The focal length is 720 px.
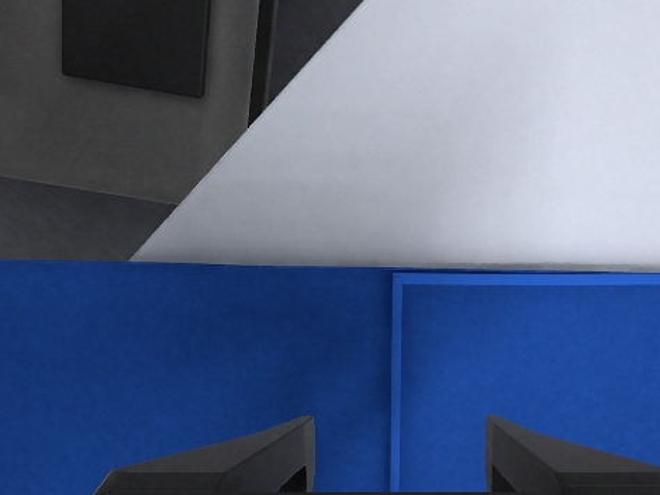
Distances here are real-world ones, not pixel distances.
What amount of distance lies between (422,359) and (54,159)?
706 mm

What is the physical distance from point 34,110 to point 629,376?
2.451 feet

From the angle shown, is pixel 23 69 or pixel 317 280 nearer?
pixel 317 280

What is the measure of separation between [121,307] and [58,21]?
638 mm

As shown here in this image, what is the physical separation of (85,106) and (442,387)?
2.233ft

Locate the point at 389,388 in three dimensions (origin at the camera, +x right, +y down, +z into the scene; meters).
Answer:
(0.020, 0.046, 0.233)

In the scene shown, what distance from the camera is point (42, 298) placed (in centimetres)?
23.4

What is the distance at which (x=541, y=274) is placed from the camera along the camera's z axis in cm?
21.0

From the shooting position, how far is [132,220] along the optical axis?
1.074 m

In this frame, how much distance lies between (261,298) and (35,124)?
68.3 cm

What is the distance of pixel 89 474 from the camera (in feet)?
0.843

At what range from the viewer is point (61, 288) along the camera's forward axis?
23.2 centimetres

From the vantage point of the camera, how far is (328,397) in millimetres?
236

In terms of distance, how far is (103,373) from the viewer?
0.241m

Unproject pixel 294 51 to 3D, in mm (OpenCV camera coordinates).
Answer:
(-44, -260, 958)

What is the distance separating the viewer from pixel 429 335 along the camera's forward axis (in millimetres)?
221

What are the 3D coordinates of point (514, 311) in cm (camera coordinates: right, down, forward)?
(5.7, 2.0, 21.6)

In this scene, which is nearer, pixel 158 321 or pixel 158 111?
pixel 158 321

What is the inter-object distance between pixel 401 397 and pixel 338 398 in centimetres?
2.1

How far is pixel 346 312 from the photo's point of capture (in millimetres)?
224
